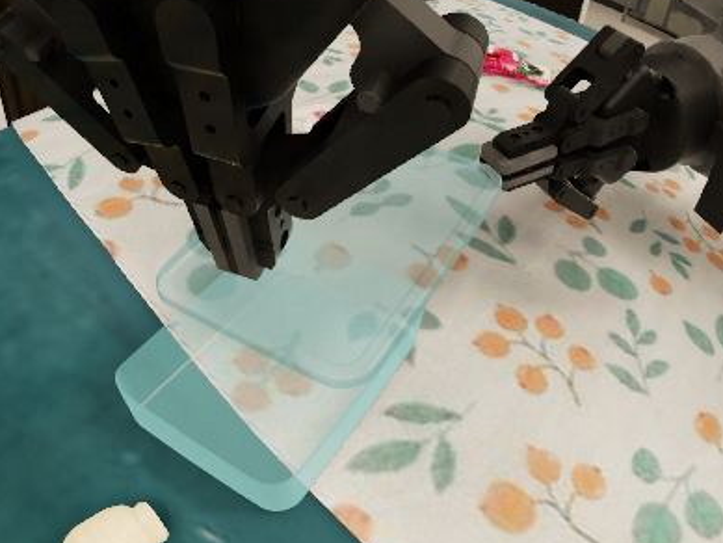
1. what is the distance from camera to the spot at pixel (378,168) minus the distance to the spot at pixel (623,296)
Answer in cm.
-25.9 centimetres.
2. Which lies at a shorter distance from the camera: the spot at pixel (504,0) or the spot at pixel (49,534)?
The spot at pixel (49,534).
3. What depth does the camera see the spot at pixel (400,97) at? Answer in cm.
8.9 centimetres.
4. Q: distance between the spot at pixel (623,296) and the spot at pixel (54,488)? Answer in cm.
38.4 centimetres.
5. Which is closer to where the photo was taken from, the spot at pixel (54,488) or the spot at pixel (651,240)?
The spot at pixel (54,488).
